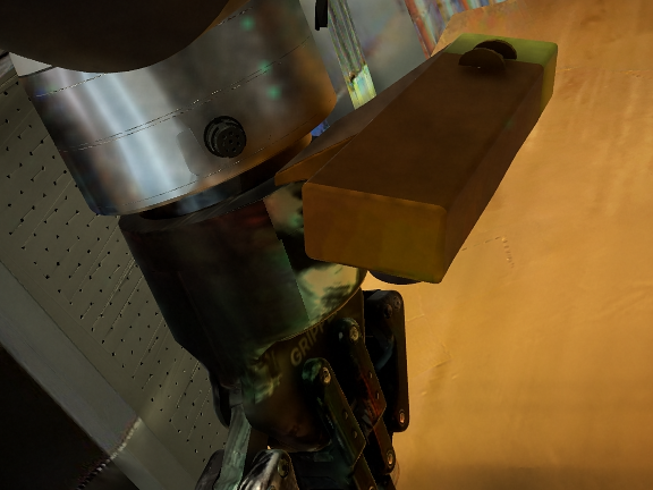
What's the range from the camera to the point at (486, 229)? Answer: Looks like 61.7cm.
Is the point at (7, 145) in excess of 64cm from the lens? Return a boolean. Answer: true
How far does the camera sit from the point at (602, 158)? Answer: It's 62.1cm away.
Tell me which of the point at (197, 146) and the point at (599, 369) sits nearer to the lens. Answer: Looks like the point at (197, 146).
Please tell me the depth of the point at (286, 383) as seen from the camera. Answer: The depth is 27.3cm.
